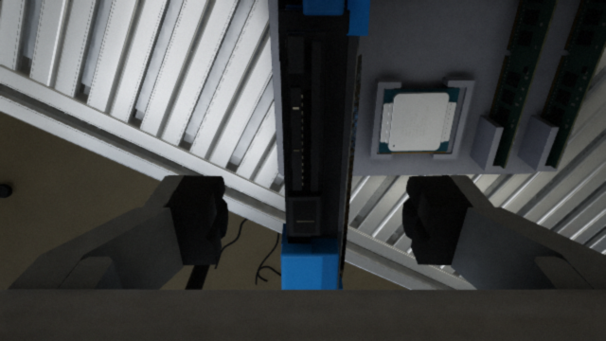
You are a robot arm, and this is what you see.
The camera is separated from the silver cpu seen at (x=431, y=107) by 23.3 cm.
The silver cpu seen at (x=431, y=107) and the ram stick seen at (x=587, y=20) sit about 10.1 cm from each other.
The distance from the camera to the surface at (x=580, y=140) is 26.4 cm.
Comparing how far the hard drive caddy seen at (x=321, y=95) and the surface at (x=424, y=42) are from the camera, the farther is the surface at (x=424, y=42).
The ram stick seen at (x=587, y=20) appears at a camera distance of 20.6 cm.
The distance from the camera to the surface at (x=188, y=10) comes out to 22.1 cm.
For the surface at (x=231, y=237) versus the surface at (x=500, y=260), the deeper object is the surface at (x=231, y=237).
The estimated depth of the surface at (x=504, y=210) from the camera is 7.4 cm.
